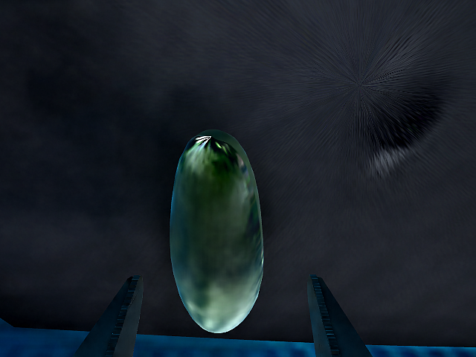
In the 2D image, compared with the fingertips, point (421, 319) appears lower.
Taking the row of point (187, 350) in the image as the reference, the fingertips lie above it.
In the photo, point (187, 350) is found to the left of the gripper.
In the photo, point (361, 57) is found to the right of the gripper.
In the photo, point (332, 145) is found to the right of the gripper.
